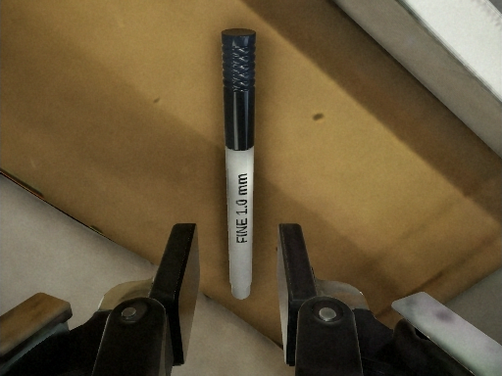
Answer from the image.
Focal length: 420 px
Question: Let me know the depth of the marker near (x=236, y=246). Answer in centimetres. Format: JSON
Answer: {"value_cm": 19.4}

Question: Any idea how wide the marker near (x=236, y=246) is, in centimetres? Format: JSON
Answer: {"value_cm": 1.1}

